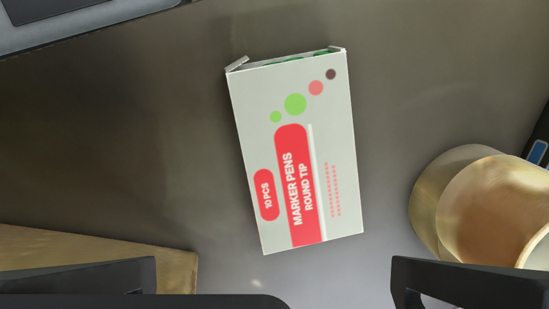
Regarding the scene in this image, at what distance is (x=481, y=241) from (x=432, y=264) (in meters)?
0.151

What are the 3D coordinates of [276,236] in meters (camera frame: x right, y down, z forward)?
(0.001, 0.061, 0.282)

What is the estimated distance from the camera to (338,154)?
268 mm

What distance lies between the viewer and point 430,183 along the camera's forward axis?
0.304 meters

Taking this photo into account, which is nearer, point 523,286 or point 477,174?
point 523,286

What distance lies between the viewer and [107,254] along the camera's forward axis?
0.277 metres

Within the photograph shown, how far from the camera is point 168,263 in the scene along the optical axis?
288mm

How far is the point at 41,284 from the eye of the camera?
7.7 cm

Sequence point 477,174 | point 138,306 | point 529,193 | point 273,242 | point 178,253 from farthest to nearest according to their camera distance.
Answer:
point 178,253 > point 273,242 > point 477,174 > point 529,193 > point 138,306

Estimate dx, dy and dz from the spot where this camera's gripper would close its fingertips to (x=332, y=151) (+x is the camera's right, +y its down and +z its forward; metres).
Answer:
(0.041, -0.047, 0.122)

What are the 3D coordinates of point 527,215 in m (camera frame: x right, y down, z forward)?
(0.141, 0.034, 0.212)

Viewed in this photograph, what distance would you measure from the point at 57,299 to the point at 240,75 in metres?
0.192

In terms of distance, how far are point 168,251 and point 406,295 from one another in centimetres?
21.7

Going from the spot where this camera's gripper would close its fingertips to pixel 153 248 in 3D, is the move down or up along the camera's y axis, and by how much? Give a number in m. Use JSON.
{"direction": "down", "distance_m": 0.029}

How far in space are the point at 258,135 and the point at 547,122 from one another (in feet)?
0.789

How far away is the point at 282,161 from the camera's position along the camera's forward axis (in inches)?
10.36

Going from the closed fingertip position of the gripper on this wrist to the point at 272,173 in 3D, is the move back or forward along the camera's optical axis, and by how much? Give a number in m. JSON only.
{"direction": "forward", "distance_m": 0.121}

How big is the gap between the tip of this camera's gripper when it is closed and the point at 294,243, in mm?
144

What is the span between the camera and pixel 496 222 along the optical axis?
22.5cm

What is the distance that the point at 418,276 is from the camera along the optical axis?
0.384 ft

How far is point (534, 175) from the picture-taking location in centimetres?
23.5

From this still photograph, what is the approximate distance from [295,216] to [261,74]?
0.106 meters

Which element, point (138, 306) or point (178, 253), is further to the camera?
point (178, 253)

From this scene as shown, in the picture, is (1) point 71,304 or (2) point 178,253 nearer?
(1) point 71,304

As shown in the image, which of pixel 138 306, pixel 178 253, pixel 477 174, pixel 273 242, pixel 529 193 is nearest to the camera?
pixel 138 306

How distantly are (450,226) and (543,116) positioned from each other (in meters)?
0.141

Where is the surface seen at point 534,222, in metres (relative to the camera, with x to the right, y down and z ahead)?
(0.141, 0.037, 0.207)
